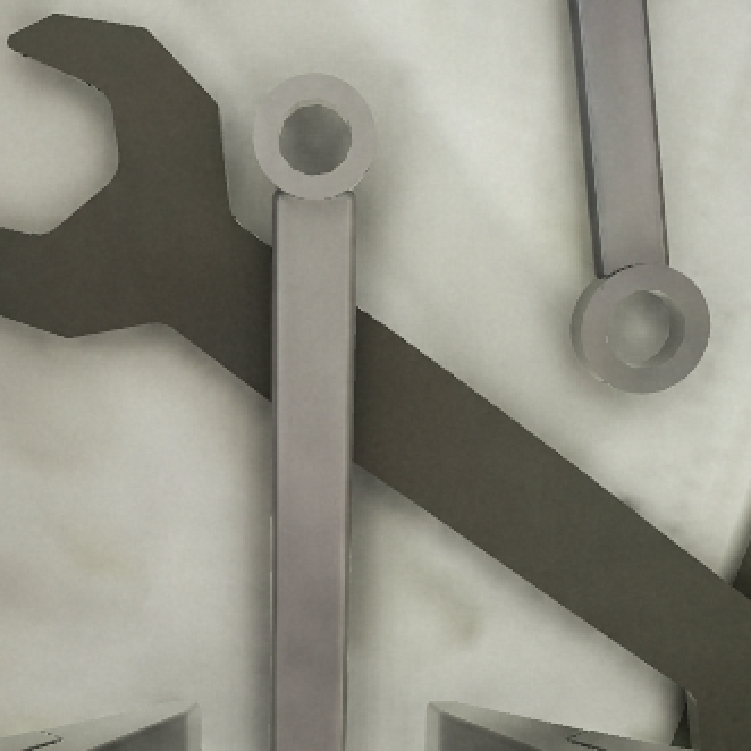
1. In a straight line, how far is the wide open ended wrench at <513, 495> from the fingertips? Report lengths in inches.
1.7 inches
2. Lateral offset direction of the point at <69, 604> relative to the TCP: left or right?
left
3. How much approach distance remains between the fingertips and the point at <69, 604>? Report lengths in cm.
1.5 centimeters
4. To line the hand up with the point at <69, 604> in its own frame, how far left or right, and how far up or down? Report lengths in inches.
left: 1.4 inches / up: 0.5 inches
